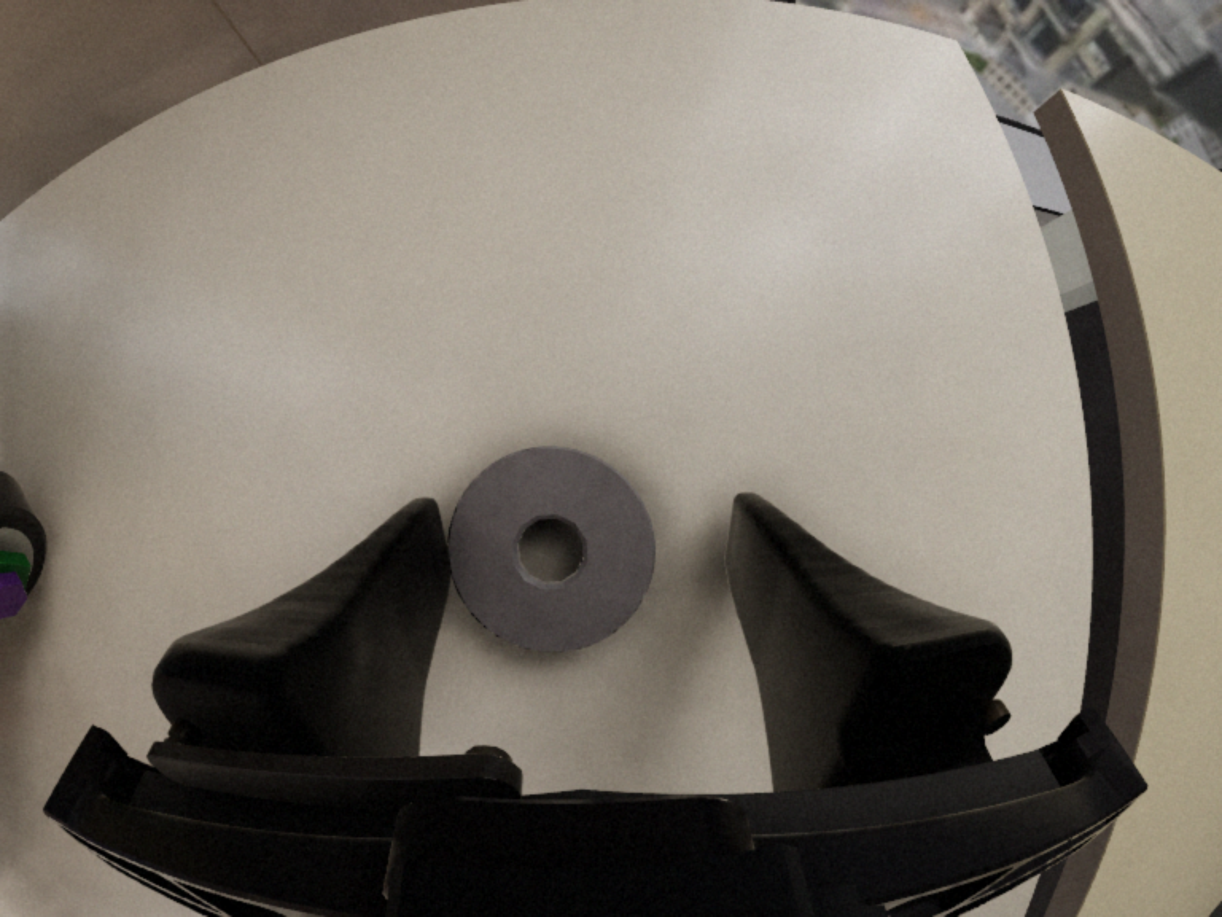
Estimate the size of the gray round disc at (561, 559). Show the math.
True size ≈ 4.7 cm
Opposite edges: (477, 475), (625, 623)
Size in pixels = √((625 − 477)² + (623 − 475)²) = 209 px
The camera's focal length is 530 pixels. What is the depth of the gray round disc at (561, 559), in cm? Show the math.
Distance from the camera = focal length × true size / size in pixels = 530 × 4.7 / 209 = 11.9 cm
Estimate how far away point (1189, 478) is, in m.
0.136
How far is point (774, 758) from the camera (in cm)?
8.3
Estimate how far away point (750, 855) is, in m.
0.020
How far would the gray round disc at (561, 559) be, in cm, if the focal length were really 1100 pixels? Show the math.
Distance from the camera = focal length × true size / size in pixels = 1100 × 4.7 / 209 = 24.7 cm
